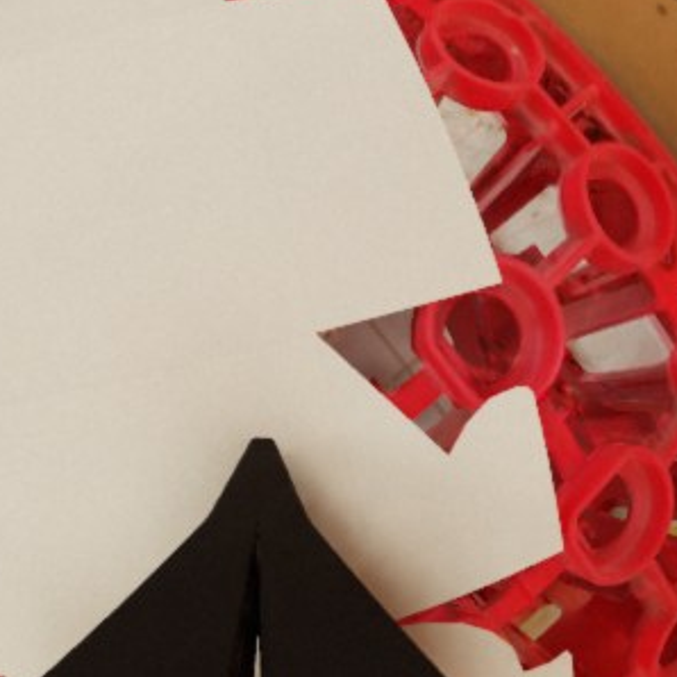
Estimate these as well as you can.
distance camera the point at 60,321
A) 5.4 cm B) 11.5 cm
B) 11.5 cm

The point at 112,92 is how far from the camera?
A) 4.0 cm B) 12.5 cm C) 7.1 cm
B) 12.5 cm

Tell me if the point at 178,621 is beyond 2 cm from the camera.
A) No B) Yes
B) Yes

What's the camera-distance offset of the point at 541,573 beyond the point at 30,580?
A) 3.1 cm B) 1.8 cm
A) 3.1 cm

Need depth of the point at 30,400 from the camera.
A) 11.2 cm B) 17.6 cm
A) 11.2 cm

